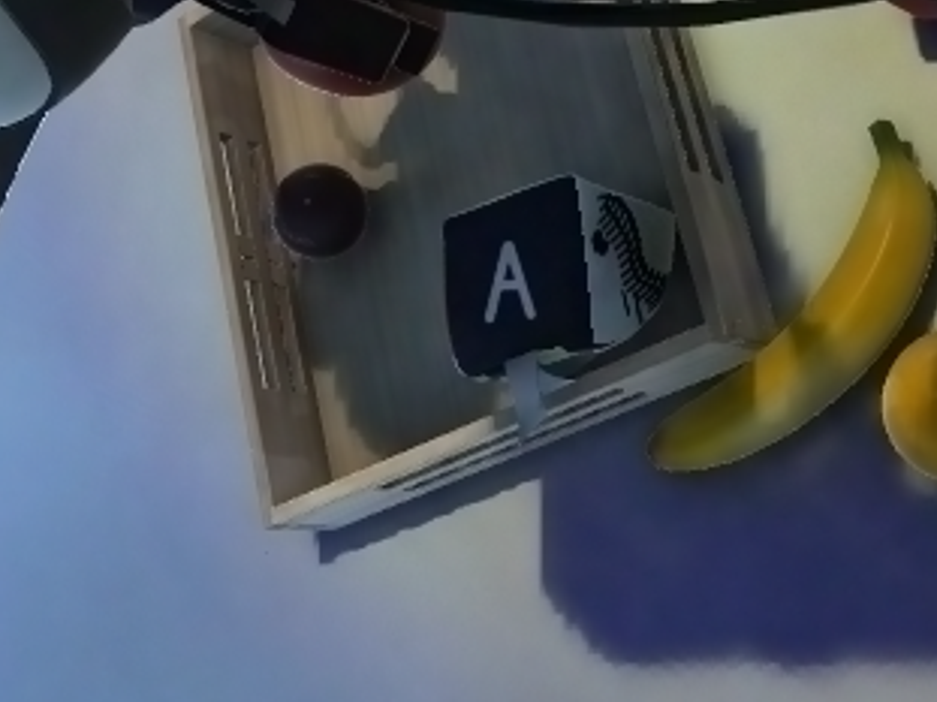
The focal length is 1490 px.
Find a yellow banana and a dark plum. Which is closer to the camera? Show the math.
Yellow banana: pixel (875, 281), depth ≈ 60.7 cm
Dark plum: pixel (323, 194), depth ≈ 77.0 cm
Depths: 60.7 < 77.0
Closer to the camera: yellow banana
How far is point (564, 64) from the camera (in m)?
0.75
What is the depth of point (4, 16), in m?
0.33
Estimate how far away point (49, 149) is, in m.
0.98
